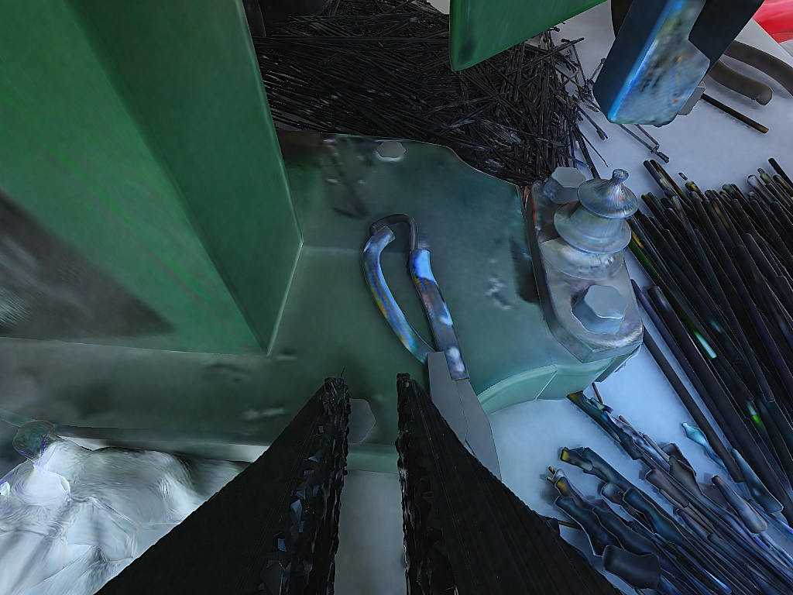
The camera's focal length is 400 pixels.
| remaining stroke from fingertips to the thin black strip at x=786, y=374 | 0.026 meters. |
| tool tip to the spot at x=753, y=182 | 0.239 meters. |
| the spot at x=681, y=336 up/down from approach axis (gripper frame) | Down 0.021 meters. |
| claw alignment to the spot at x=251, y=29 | Left 0.086 meters; up 0.092 meters. |
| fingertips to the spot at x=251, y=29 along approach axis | 0.261 meters. |
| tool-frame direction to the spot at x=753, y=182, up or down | Up. |
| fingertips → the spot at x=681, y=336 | 0.131 meters. |
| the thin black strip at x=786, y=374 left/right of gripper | Right. |
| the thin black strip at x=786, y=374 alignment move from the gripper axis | Right 0.139 meters; down 0.019 meters. |
